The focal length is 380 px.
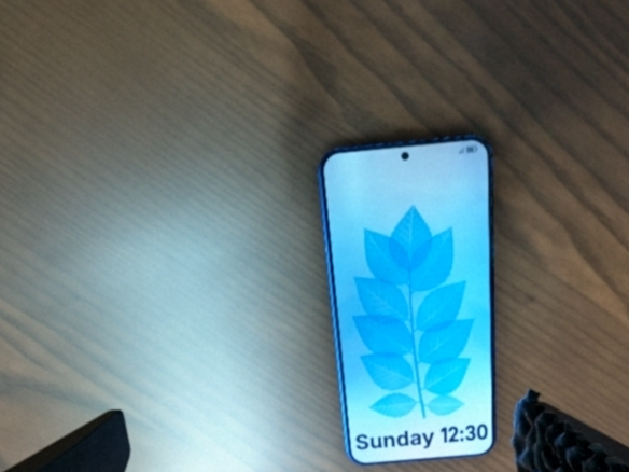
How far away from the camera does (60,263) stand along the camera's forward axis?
0.184 metres

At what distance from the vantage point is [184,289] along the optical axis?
185mm

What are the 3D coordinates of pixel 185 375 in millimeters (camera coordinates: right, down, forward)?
(-64, 70, 192)

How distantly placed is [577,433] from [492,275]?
0.365ft

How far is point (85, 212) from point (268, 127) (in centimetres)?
9.2

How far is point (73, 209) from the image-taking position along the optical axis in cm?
17.9

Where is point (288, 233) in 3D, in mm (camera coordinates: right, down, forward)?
(-12, -1, 179)

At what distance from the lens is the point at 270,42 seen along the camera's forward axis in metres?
0.166

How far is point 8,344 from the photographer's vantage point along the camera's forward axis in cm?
19.1

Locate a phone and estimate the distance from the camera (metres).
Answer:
(432, 214), 0.167 metres

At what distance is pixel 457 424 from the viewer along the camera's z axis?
184 mm

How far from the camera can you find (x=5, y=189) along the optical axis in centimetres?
17.8

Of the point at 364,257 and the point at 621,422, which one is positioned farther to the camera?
the point at 621,422

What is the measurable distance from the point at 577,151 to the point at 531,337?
92 millimetres

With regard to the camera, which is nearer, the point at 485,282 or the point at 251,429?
the point at 485,282

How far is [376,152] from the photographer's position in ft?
0.537

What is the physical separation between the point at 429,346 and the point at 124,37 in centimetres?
19.2
